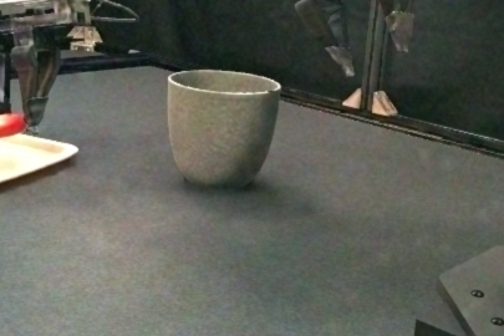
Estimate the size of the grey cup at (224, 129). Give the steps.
Physical span ≈ 9.6 cm
Opposite edges: (169, 129), (274, 129)
Apparent span = 274 − 169 = 105 px
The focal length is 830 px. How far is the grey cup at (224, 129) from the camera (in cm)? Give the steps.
Depth = focal length × physical span ÷ apparent span = 830 × 9.6 ÷ 105 = 75.9 cm
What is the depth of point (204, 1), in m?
1.285
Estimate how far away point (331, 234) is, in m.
0.690
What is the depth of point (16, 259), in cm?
58.4
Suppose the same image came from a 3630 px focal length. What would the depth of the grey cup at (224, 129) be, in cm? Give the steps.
Depth = focal length × physical span ÷ apparent span = 3630 × 9.6 ÷ 105 = 331.9 cm
